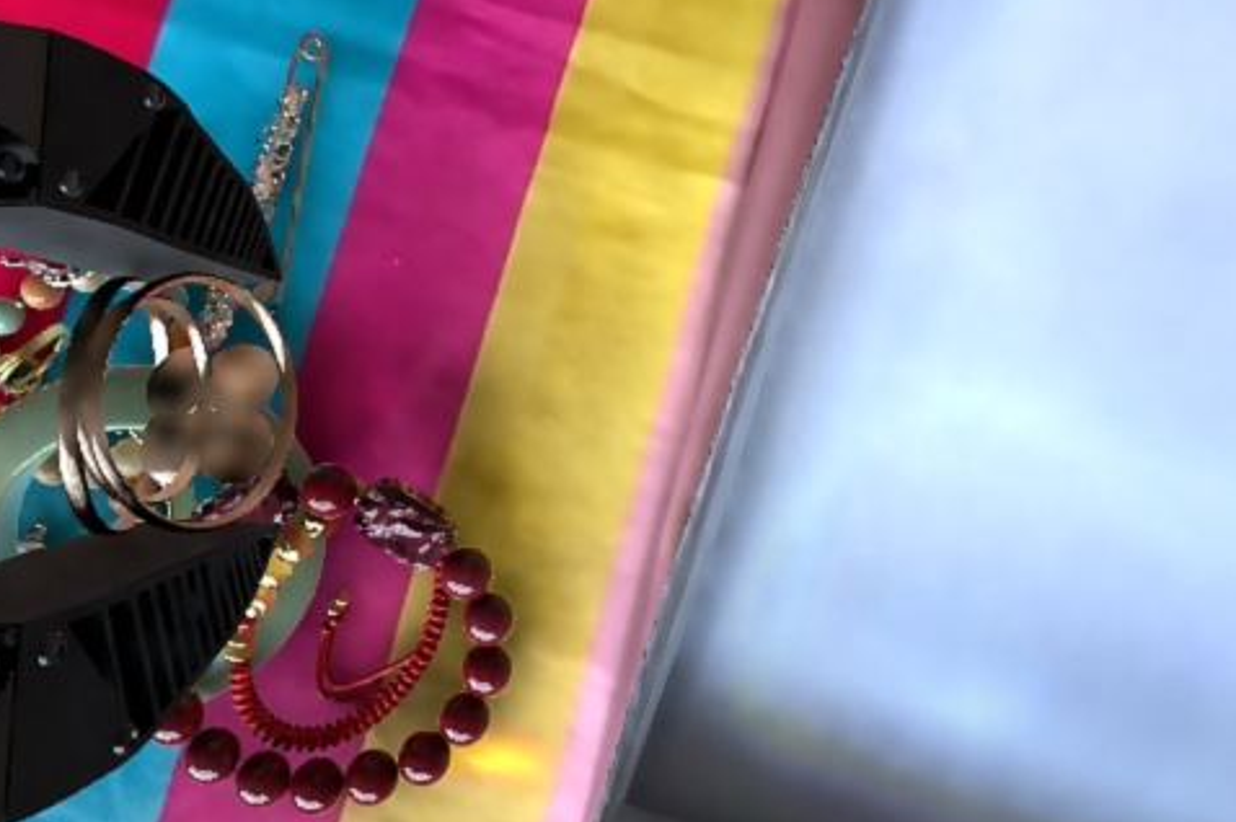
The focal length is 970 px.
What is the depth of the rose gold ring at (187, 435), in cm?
15.5
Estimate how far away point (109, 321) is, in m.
0.15
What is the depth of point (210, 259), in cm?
15.3
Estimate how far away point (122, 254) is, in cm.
14.9
